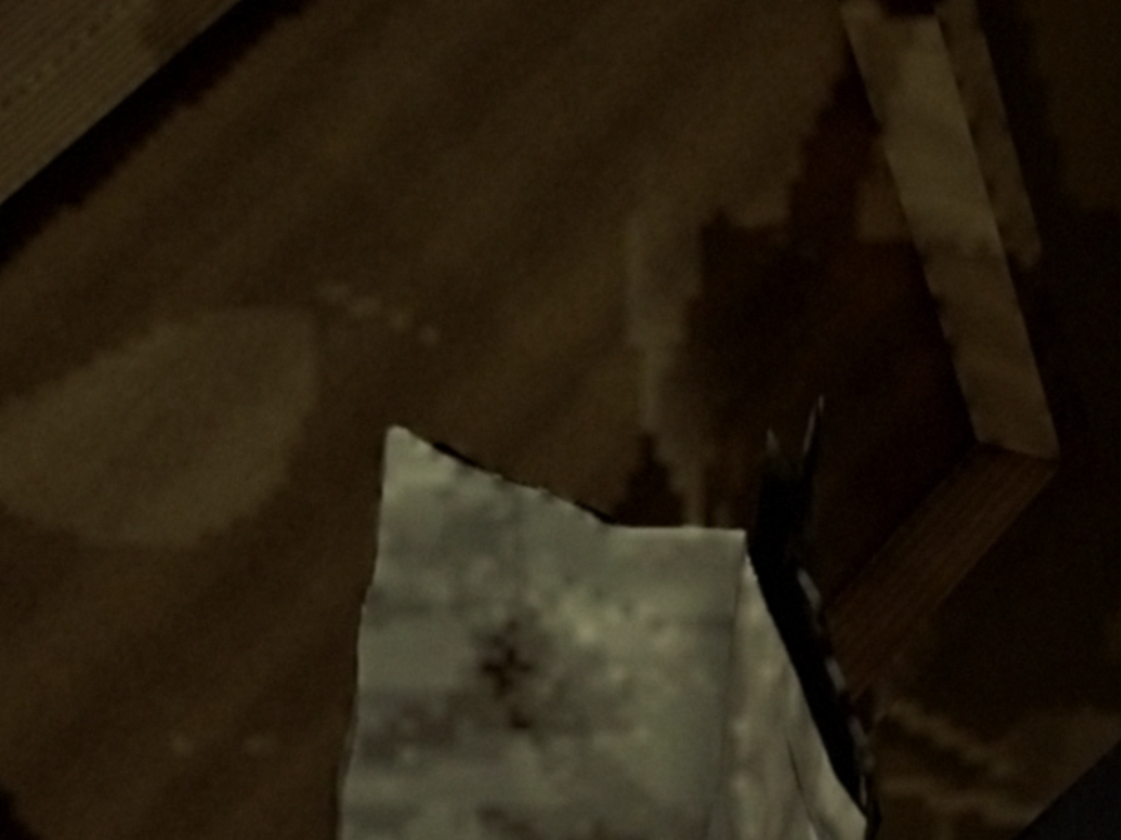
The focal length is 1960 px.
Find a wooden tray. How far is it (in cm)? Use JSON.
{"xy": [945, 536], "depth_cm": 32.5}
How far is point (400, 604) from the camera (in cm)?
17.4
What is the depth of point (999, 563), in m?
0.322
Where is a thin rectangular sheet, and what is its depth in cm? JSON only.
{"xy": [553, 837], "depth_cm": 18.2}
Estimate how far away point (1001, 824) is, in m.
0.395
